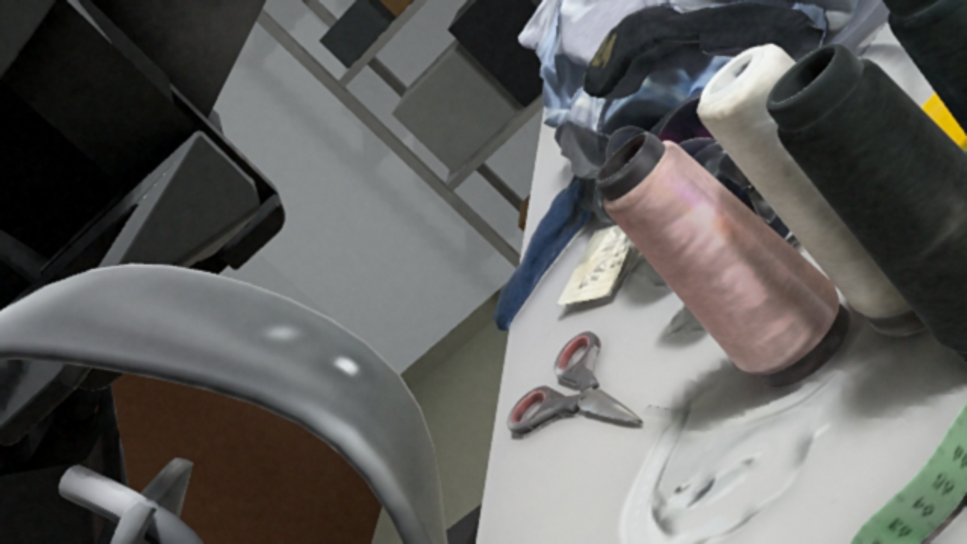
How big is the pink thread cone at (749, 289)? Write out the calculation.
Real span ~ 12.6 cm
Edge pixels: (613, 152), (824, 364)
Span in pixels = sqrt((824 - 613)**2 + (364 - 152)**2) = 299 px
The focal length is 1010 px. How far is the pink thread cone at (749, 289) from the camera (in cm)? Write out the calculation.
Depth = focal length * real span / span in pixels = 1010 * 12.6 / 299 = 42.6 cm
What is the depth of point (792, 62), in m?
0.371
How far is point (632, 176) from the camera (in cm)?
40.5
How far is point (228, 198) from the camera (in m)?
0.200
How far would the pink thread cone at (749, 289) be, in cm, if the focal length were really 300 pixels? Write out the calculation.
Depth = focal length * real span / span in pixels = 300 * 12.6 / 299 = 12.6 cm
